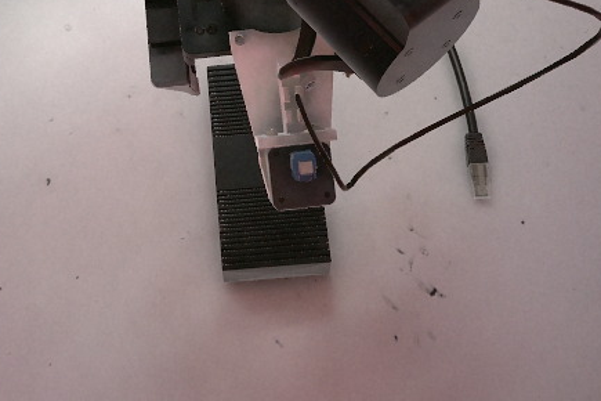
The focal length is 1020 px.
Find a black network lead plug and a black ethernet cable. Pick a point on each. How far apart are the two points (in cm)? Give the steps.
Black network lead plug: at (478, 177), depth ~ 65.1 cm
Black ethernet cable: at (451, 53), depth ~ 69.4 cm
Difference across the image ~ 8.1 cm
Depth difference = 69.4 - 65.1 = 4.3 cm
Total distance = sqrt(difference across the image**2 + depth difference**2) = sqrt(8.1**2 + 4.3**2) = 9.2 cm
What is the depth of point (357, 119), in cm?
68.3
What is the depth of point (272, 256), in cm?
61.6
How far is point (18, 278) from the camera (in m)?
0.648
